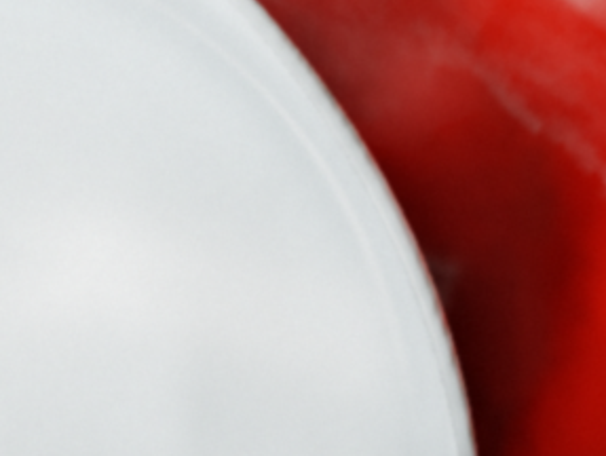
Which is farther out, the surface at (20, 117) or the surface at (277, 226)? The surface at (20, 117) is more distant.
Determine the distance from the surface at (20, 117) to the surface at (277, 226). It comes to 54 millimetres.
Which is closest to the camera between the surface at (20, 300) and the surface at (393, 178)? I'd say the surface at (393, 178).
Find the depth of the surface at (106, 214). 109 millimetres, roughly.
Tell me how far into the scene the surface at (203, 334) sits, measured from the camera. That's 102 millimetres.
how far away is the surface at (163, 125) from the camera in this shot Roughly 99 millimetres from the viewpoint.
